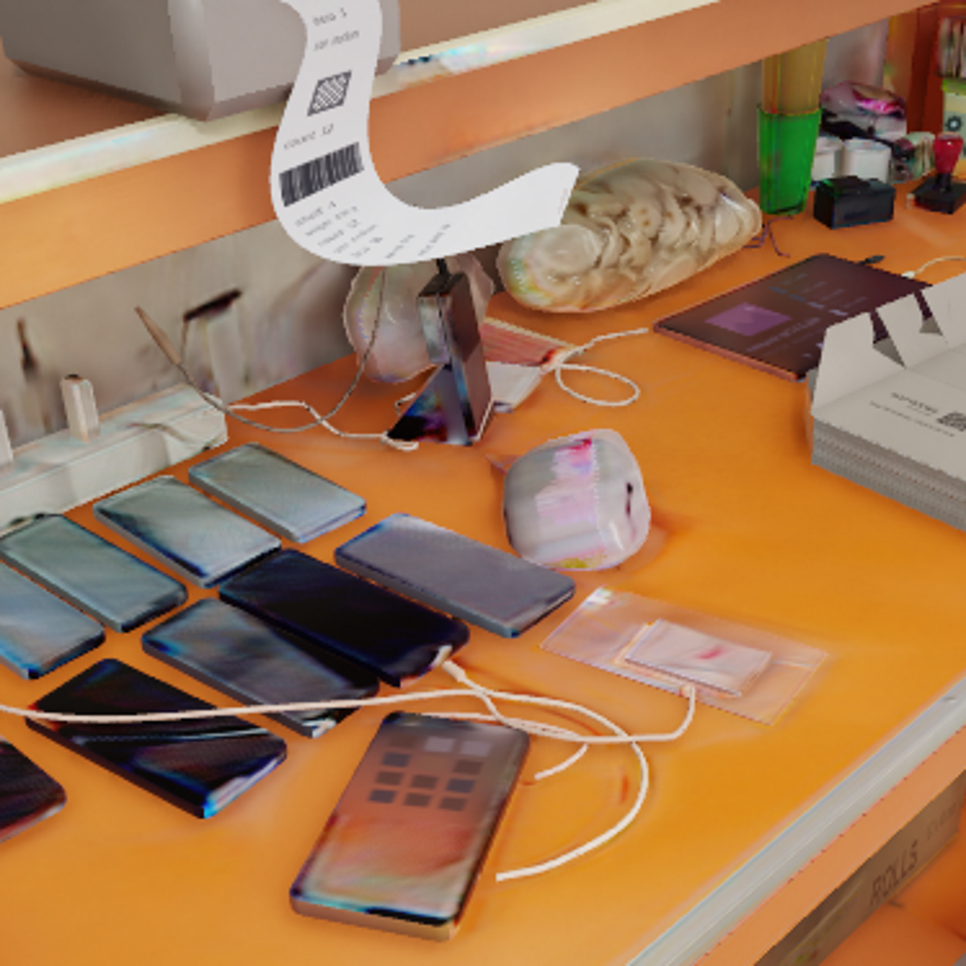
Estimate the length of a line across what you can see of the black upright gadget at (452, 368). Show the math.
True size ≈ 12.4 cm
Endpoints: (436, 443), (470, 292)
Size in the image = √((470 - 436)² + (443 - 292)²) = 155 px
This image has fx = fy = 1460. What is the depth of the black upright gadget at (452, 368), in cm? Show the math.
Distance = focal length × true size / size in the image = 1460 × 12.4 / 155 = 116.8 cm
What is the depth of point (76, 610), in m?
0.979
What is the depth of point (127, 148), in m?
0.739
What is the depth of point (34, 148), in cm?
72.5
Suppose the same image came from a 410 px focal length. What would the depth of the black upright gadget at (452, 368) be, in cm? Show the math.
Distance = focal length × true size / size in the image = 410 × 12.4 / 155 = 32.8 cm
